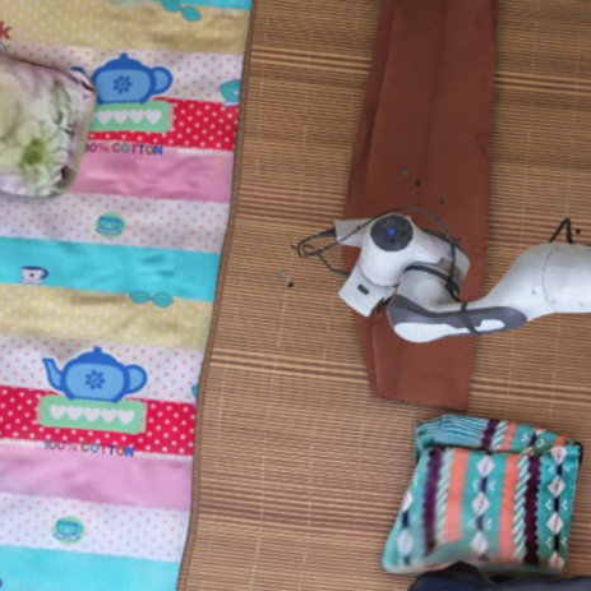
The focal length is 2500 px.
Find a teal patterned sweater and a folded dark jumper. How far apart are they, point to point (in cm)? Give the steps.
Teal patterned sweater: at (504, 512), depth ~ 435.6 cm
Folded dark jumper: at (462, 580), depth ~ 422.6 cm
Difference across the image ~ 13.6 cm
Depth difference = 435.6 - 422.6 = 13.0 cm
Straight-line distance = sqrt(difference across the image**2 + depth difference**2) = sqrt(13.6**2 + 13.0**2) = 18.8 cm
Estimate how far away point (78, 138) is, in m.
4.596
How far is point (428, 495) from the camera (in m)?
4.385
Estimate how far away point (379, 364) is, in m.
4.433
